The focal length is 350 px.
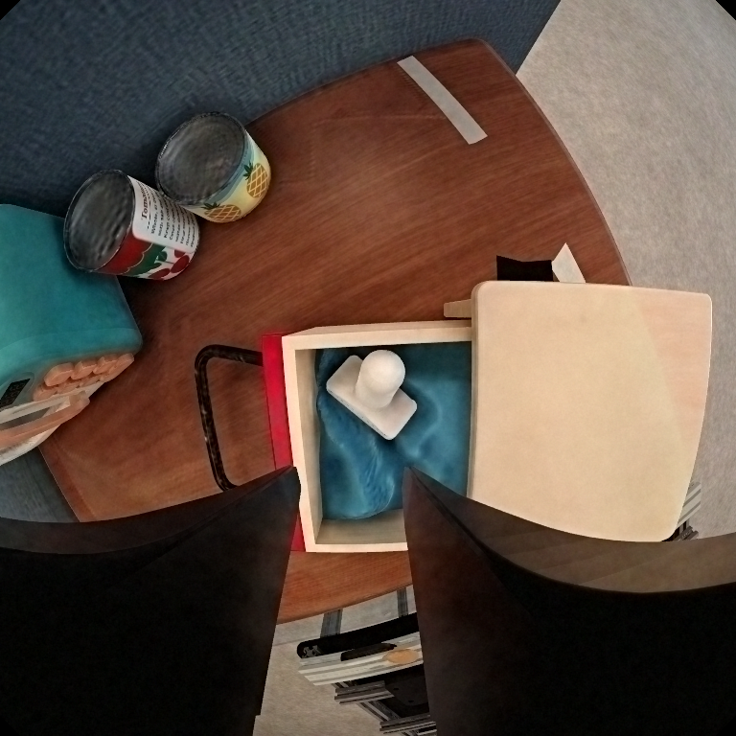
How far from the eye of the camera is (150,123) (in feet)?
0.496

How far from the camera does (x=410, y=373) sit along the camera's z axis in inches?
7.68

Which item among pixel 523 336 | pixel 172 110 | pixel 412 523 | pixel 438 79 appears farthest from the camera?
pixel 438 79

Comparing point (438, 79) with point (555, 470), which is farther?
point (438, 79)

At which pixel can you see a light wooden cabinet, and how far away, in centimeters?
(638,362), 12.8 centimeters

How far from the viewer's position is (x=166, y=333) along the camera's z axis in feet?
0.766

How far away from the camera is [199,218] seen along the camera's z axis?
0.722ft

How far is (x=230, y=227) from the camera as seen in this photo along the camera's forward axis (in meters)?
0.221

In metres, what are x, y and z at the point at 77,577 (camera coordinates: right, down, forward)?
(-0.025, 0.018, 0.018)

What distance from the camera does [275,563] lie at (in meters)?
0.072

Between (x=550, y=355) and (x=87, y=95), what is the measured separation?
261 millimetres

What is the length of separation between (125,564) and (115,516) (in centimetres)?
35.3

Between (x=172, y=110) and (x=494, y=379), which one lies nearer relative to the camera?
(x=494, y=379)

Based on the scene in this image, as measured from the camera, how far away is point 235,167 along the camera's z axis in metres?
0.168

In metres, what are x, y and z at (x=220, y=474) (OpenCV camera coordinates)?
(-0.095, 0.069, 0.205)

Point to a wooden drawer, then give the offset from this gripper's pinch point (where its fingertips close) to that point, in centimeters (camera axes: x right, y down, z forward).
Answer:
(296, 443), offset (-2.7, 0.1, 5.3)

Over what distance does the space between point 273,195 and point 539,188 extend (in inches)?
7.52

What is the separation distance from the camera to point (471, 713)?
1.12 inches

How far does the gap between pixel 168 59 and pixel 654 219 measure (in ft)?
4.256
